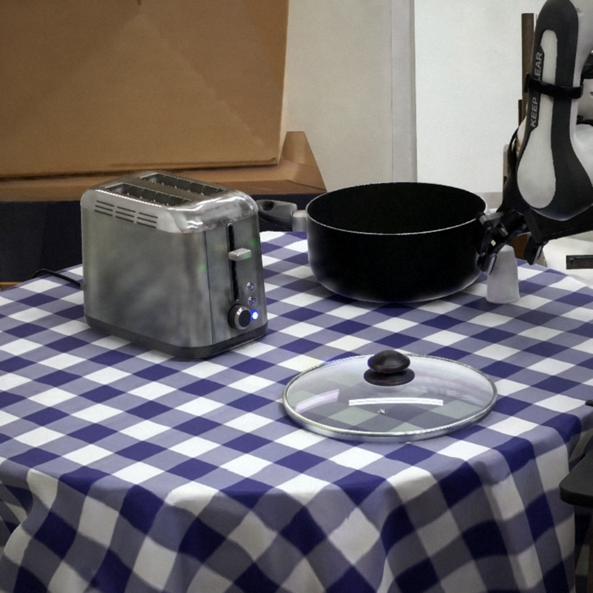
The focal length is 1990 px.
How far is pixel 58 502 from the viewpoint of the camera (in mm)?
2139

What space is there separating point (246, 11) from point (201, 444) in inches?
44.33

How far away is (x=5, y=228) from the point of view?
3.17 metres

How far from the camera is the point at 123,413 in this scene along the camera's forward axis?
2295mm

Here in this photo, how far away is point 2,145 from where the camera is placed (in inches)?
126.31

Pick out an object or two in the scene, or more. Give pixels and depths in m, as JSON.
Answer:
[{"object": "black pot", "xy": [415, 221], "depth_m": 2.793}, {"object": "clear glass pot lid", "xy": [358, 389], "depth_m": 2.260}, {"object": "silver toaster", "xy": [204, 261], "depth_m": 2.407}]

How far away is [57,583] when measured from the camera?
2146mm

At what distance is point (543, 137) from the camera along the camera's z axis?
89.84 inches

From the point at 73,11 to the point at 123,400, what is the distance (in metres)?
1.00

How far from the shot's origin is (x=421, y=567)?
7.068 ft

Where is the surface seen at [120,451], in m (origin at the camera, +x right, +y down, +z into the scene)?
(-0.195, 0.171, 2.192)

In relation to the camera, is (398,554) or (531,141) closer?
(398,554)

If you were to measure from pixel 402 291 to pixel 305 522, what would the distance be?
0.57 m

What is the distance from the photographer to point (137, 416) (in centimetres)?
228.5

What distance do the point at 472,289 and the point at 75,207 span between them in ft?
2.53

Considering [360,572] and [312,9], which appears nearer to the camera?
[360,572]

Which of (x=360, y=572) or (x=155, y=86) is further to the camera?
(x=155, y=86)

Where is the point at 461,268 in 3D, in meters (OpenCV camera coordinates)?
(0.216, -0.037, 2.601)
